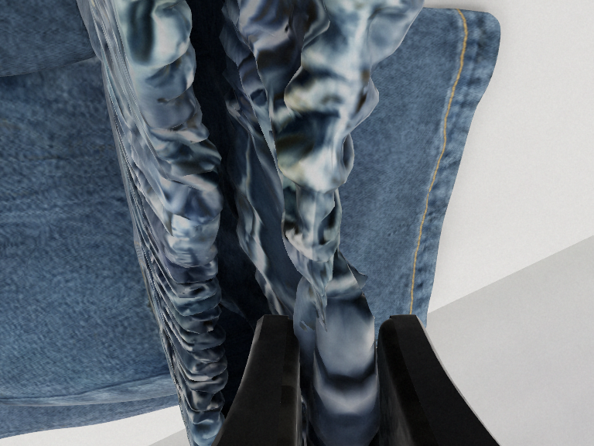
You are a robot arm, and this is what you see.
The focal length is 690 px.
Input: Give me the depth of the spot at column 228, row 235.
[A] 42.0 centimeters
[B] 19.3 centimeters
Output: B
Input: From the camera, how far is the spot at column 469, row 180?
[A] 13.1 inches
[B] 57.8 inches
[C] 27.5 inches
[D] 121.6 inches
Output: A
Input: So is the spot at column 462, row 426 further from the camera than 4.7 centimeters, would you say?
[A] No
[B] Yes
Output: B
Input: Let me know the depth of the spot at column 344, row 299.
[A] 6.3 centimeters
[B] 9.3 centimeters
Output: B
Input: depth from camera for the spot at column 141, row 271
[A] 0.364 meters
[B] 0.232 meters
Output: B
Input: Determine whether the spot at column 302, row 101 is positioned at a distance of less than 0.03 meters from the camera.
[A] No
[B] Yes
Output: A
